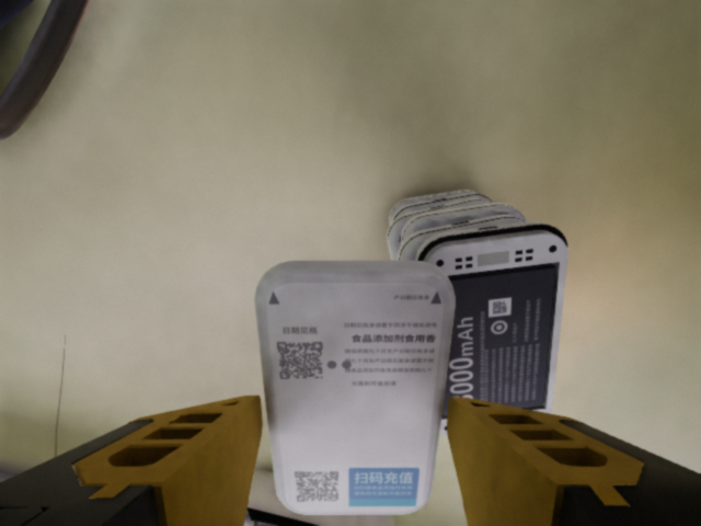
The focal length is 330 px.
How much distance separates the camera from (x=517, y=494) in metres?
0.063

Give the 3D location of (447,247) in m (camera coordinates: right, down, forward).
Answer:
(0.037, -0.006, 0.127)

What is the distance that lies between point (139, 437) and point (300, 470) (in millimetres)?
65

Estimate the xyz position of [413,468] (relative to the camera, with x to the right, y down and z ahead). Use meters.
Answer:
(0.022, 0.073, 0.118)

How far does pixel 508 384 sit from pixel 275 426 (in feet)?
0.343

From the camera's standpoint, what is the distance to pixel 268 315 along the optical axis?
9.6 cm

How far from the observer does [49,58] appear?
6.46 inches

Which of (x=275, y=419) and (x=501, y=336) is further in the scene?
(x=501, y=336)

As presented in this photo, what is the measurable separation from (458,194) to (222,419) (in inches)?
6.70

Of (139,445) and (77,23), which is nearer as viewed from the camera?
(139,445)

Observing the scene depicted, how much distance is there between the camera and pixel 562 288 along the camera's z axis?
0.133m

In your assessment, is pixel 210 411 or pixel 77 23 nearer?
pixel 210 411

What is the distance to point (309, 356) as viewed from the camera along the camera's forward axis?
101mm

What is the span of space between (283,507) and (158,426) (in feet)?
0.849

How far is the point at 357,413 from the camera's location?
109 millimetres

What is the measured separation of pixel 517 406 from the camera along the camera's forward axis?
0.155 metres

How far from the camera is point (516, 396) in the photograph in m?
0.153

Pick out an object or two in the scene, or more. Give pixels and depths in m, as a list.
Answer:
- white rounded slab (342, 384): 0.105 m
- black headband rig (15, 99): 0.163 m
